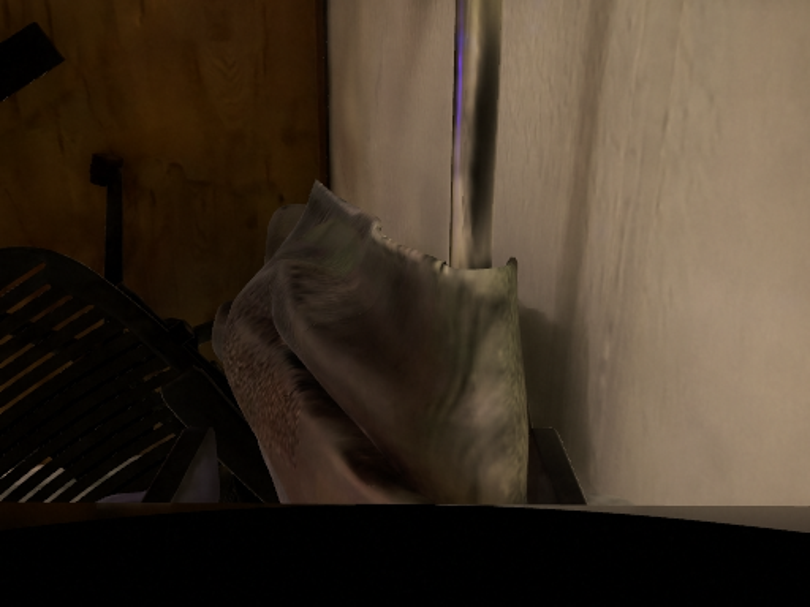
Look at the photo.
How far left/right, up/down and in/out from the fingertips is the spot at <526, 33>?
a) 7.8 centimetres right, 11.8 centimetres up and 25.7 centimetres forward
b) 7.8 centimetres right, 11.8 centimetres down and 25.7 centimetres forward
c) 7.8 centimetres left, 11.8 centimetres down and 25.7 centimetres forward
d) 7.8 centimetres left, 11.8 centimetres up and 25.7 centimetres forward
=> a)
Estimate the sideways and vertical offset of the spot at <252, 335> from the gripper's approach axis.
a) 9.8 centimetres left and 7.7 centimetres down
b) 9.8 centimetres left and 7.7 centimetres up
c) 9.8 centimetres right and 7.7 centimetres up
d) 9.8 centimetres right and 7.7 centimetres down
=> a)
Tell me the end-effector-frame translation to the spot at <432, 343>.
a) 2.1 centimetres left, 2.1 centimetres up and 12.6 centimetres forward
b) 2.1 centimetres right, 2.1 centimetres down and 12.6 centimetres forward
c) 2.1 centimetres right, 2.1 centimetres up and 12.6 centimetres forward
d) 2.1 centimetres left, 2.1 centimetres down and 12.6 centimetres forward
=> b)
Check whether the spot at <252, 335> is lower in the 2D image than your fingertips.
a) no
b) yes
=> a)
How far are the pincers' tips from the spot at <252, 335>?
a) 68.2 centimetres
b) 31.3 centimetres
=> b)
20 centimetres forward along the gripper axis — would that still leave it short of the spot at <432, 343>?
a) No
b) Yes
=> a)
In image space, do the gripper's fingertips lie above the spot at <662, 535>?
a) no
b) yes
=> b)
